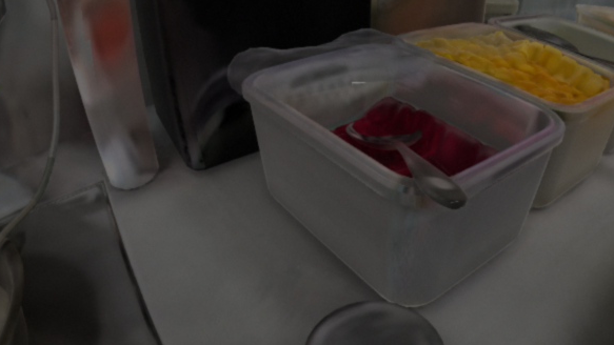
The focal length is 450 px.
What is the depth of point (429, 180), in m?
0.196
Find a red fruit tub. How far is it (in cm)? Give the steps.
Position in the image: (367, 68)
Edge pixels: (239, 94), (521, 229)
Size in the image = sqrt((521 - 239)^2 + (229 - 94)^2) = 313 px
Actual size: about 22.6 cm
Distance = focal length * actual size / size in the image = 450 * 22.6 / 313 = 32.5 cm
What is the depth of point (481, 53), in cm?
41.4
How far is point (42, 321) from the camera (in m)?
0.266
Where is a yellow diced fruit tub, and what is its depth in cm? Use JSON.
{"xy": [581, 144], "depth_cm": 34.7}
